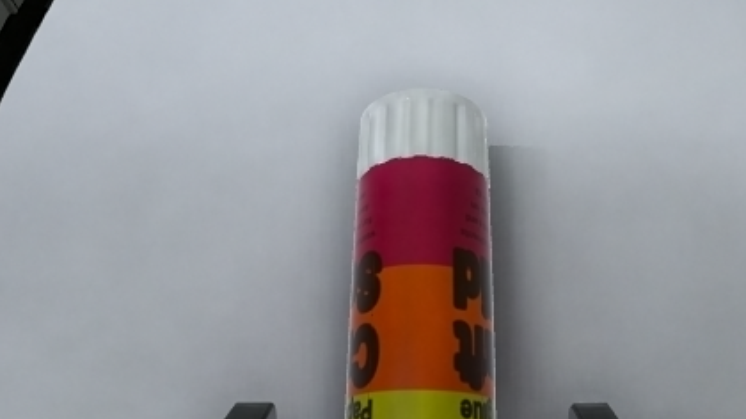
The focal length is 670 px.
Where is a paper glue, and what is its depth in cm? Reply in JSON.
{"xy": [409, 139], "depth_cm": 13.8}
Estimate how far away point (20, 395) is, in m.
0.140
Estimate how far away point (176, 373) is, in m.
0.144
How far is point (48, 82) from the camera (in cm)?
18.3
